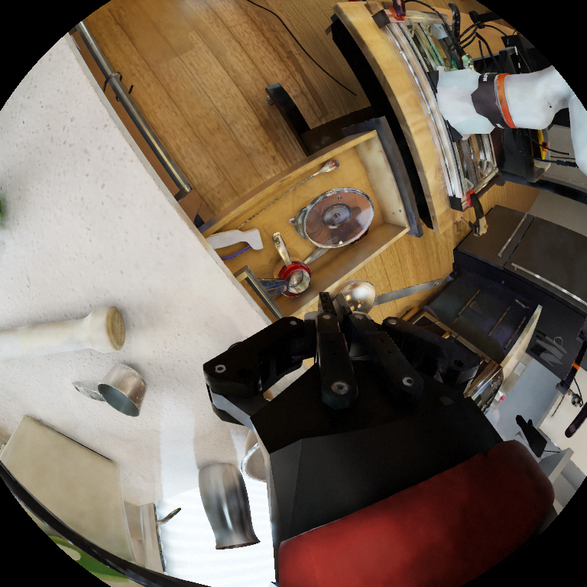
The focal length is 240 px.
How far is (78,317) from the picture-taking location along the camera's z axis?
16.6 cm

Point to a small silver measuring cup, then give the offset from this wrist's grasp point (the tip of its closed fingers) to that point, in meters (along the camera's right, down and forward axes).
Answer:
(121,377), offset (-0.193, 0.073, 0.007)

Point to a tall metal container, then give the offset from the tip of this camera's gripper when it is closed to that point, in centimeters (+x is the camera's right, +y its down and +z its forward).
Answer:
[224,513], offset (-13.4, 33.6, 7.6)

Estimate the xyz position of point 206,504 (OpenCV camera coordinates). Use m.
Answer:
(-0.142, 0.346, 0.264)

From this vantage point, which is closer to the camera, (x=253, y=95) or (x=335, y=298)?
(x=335, y=298)

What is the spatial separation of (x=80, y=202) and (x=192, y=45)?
46.27 inches

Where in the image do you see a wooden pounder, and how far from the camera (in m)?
(111, 335), 0.153 m

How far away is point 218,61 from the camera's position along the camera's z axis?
66.9 centimetres

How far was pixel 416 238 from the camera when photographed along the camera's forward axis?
1.495 m

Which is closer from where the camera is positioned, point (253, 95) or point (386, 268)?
point (253, 95)

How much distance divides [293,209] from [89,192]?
1.411 ft

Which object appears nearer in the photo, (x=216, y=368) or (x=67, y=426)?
(x=216, y=368)

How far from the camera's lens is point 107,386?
189 mm

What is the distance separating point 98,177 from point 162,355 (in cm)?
18.1

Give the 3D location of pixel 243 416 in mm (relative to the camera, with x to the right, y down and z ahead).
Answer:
(-18, 45, 77)

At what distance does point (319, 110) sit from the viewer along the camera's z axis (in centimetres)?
93.1

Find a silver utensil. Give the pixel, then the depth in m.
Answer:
(364, 292), 0.180 m

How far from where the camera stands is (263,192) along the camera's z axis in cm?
39.3

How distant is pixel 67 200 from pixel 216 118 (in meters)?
0.981

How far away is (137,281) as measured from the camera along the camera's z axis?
0.589 feet

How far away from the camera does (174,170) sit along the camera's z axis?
0.695 feet
